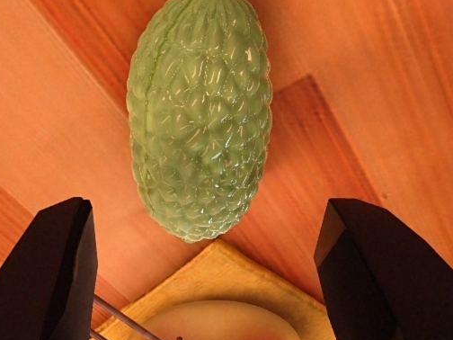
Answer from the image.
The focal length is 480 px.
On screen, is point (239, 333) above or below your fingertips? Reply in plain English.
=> Point (239, 333) appears below the fingertips in the image.
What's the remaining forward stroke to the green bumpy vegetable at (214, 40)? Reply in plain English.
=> The green bumpy vegetable at (214, 40) lies ahead of the gripper tips, along the gripper axis, by 1.0 in.
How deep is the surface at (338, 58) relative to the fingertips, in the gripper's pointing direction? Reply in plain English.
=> Looking down the gripper's axis, the fingertips are behind the surface at (338, 58) by 2.4 in.
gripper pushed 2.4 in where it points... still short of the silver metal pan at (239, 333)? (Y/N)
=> N
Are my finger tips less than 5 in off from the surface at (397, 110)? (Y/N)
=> Y
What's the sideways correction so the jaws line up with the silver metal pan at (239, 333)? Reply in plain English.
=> I need to move sideways to line up with the silver metal pan at (239, 333), and the move is 0.8 in right.
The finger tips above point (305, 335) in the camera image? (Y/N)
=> Y.
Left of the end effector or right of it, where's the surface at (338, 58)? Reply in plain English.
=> To center on the surface at (338, 58), the arm must translate right.
